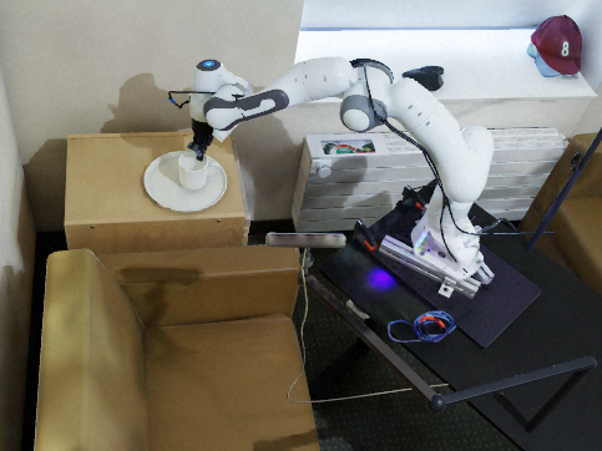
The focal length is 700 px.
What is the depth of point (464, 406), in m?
2.649
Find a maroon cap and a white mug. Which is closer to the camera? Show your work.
Maroon cap: at (563, 55), depth: about 275.2 cm
White mug: at (195, 181), depth: about 218.7 cm
Depths: 218.7 < 275.2
Closer to the camera: white mug
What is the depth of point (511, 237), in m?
2.241
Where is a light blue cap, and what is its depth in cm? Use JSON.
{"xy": [540, 62], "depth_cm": 281.7}
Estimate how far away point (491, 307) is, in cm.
203.6
